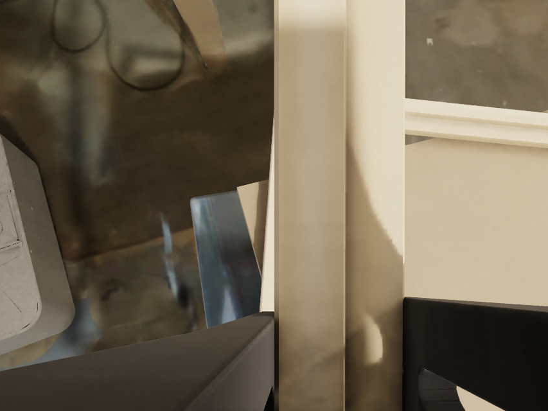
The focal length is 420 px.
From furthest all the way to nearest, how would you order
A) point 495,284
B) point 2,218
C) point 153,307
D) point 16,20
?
point 16,20 > point 153,307 > point 2,218 > point 495,284

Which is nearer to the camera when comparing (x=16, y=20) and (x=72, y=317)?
(x=72, y=317)

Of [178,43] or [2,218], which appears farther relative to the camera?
[178,43]

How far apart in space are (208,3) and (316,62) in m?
1.125

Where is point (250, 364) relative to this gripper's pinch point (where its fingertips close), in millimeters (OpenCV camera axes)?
(-13, -11, -41)

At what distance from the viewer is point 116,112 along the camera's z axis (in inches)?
51.61

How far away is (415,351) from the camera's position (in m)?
0.063

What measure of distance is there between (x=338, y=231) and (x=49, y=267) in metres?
1.088

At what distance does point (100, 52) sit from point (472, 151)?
4.468 ft

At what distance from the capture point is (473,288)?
0.895ft

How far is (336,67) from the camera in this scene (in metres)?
0.063

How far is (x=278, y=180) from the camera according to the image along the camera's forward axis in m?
0.063

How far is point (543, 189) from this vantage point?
0.299 m

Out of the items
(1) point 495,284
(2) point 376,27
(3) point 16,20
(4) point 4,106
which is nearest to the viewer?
(2) point 376,27

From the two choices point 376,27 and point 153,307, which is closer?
point 376,27

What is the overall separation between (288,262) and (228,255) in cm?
30.7

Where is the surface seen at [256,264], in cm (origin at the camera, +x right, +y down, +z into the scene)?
(-1.6, 5.2, 36.5)

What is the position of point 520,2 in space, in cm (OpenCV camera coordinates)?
(95.0, -78.2, 157.7)

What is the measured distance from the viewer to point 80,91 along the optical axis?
1322 mm

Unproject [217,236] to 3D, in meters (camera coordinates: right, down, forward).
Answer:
(-0.050, 0.028, 0.370)

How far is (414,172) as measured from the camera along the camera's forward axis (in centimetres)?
29.5

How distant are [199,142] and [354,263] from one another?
1.273 metres

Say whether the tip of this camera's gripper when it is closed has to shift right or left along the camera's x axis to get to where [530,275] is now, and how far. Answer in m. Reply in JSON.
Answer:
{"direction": "right", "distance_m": 0.164}

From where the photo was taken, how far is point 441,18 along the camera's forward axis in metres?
1.523

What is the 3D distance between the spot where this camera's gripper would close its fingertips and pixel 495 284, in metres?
0.242

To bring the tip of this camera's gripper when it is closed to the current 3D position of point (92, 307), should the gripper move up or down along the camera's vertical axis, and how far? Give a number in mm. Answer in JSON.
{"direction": "down", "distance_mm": 252}

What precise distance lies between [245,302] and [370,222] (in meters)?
0.299
